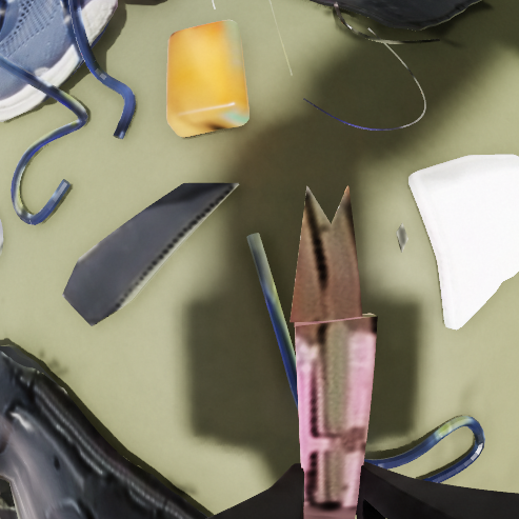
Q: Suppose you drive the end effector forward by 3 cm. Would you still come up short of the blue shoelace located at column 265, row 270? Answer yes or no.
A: Yes.
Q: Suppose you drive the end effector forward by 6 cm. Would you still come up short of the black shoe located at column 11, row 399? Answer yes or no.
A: No.
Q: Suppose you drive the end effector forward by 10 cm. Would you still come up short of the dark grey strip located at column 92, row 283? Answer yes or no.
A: No.
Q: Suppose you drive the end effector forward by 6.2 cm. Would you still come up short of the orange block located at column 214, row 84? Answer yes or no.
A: No.
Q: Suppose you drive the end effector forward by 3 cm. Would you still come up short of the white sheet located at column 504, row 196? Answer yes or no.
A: Yes.
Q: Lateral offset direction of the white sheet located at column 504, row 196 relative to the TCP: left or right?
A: Right.
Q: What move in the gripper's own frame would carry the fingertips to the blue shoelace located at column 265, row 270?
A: 2.4 cm to the left, 7.1 cm up, 5.4 cm forward.
